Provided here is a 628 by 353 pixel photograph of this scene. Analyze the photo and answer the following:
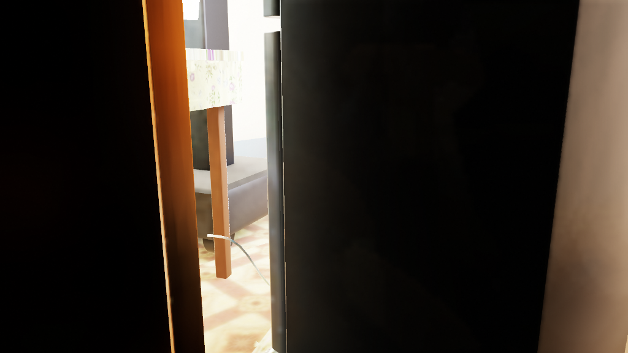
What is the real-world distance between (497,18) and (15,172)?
0.638 metres

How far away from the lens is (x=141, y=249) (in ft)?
2.457

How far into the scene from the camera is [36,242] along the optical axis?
64.2 centimetres

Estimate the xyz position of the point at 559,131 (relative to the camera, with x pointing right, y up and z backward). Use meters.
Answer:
(0.279, 0.051, -0.531)

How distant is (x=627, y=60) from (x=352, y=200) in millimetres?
442

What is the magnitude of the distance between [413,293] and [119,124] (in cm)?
51.2

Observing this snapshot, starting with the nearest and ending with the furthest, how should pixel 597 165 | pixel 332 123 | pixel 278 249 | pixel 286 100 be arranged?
pixel 597 165
pixel 332 123
pixel 286 100
pixel 278 249

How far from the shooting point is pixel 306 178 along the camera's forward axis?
34.02 inches

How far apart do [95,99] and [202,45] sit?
1112mm

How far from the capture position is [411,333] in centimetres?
73.9

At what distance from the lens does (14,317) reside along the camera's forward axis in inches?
25.14

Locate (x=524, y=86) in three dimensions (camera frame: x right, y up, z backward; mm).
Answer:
(248, 106, -550)

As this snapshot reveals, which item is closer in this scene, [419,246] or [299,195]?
[419,246]

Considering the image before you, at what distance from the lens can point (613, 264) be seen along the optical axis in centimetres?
79.6

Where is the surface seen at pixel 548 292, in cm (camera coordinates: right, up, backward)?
(29.5, -14.5, -58.9)

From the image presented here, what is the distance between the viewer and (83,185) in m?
0.672

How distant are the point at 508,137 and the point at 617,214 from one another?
0.334 meters

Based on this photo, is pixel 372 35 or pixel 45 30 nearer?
pixel 45 30

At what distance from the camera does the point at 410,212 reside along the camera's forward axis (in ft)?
2.302

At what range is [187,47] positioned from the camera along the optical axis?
5.694 ft

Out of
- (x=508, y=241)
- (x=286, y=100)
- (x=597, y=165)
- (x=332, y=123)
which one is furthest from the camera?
(x=286, y=100)

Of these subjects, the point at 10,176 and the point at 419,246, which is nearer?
the point at 10,176

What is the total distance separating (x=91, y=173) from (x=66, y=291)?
175 millimetres
